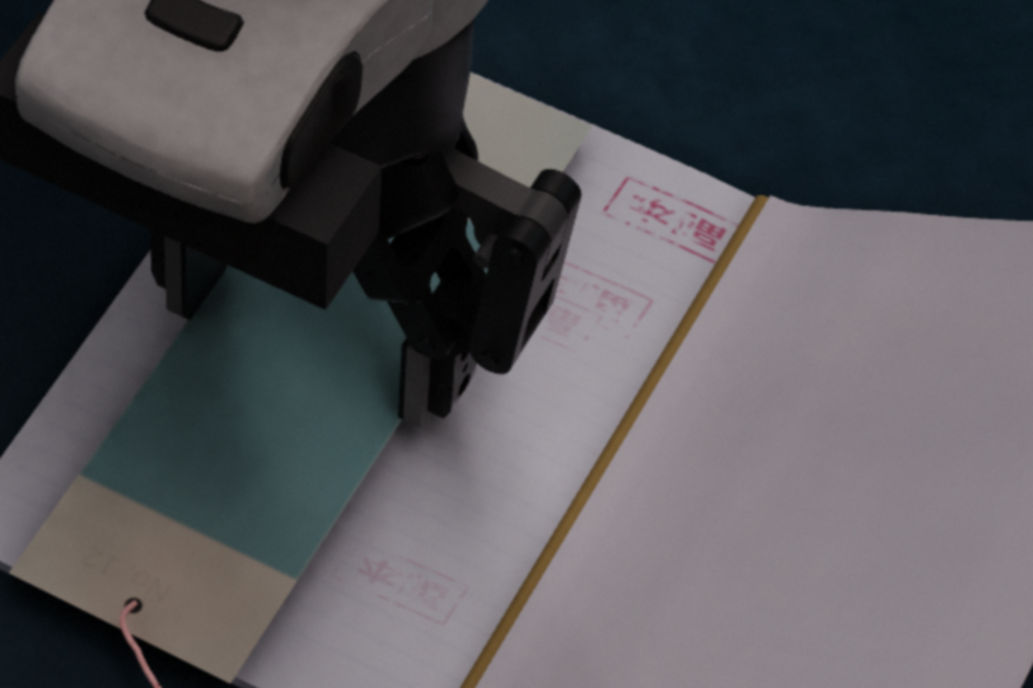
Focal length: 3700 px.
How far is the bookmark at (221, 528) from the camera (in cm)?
99.7
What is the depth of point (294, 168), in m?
0.813
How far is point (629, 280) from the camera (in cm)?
103.1
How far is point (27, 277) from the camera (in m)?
1.038
